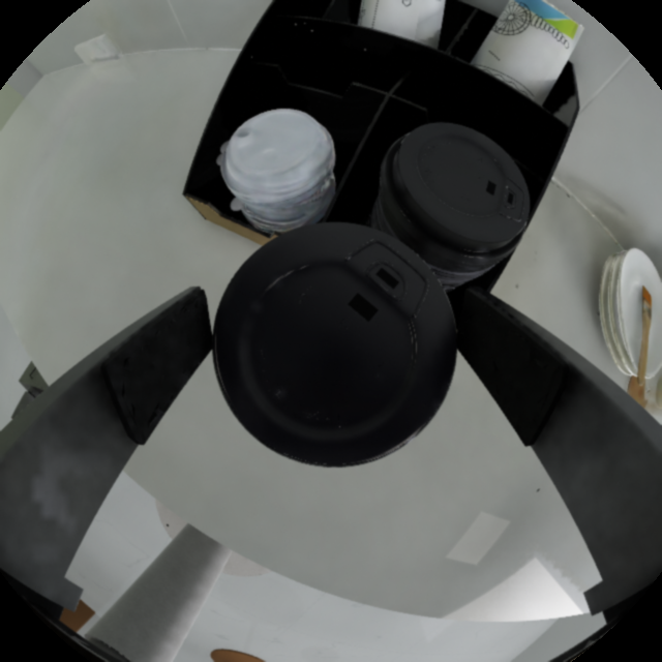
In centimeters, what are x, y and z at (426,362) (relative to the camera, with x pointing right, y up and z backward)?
(2.9, -1.0, -8.3)

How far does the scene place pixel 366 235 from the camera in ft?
0.286

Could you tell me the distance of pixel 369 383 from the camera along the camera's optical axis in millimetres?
84

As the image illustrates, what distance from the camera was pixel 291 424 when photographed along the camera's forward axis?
3.26 inches

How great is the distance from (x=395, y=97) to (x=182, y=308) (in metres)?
0.196

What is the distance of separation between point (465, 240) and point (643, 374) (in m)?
0.301

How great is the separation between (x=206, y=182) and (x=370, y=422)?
24.7 cm

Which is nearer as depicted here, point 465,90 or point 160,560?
point 465,90

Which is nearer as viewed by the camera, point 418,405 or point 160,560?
point 418,405

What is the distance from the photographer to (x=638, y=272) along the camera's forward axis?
0.200m

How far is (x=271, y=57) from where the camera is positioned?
167 mm

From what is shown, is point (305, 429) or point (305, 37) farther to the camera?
point (305, 37)

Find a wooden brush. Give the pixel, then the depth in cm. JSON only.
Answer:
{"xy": [645, 298], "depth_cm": 19.4}

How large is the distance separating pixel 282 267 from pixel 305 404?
43mm

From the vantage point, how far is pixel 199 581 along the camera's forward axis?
40.7cm

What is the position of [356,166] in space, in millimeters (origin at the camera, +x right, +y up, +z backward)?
(19, 120, -181)

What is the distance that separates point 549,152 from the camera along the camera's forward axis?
132 millimetres

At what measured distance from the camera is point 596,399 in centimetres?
3.3
